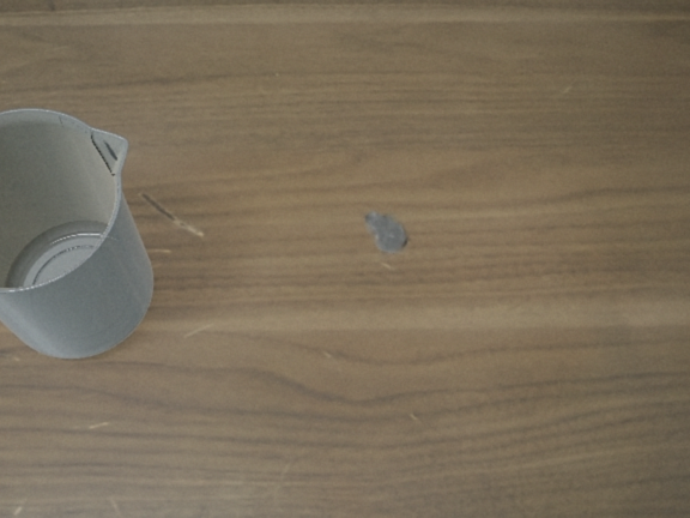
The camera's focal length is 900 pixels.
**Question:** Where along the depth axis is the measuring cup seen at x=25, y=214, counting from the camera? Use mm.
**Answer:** About 400 millimeters.

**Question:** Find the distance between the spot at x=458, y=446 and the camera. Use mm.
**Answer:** About 389 millimeters.

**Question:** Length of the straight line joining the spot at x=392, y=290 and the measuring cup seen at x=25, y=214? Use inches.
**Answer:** About 6.7 inches.

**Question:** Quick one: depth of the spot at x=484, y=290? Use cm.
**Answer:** About 41.9 centimeters.

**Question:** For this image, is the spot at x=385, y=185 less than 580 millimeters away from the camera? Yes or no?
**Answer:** Yes.

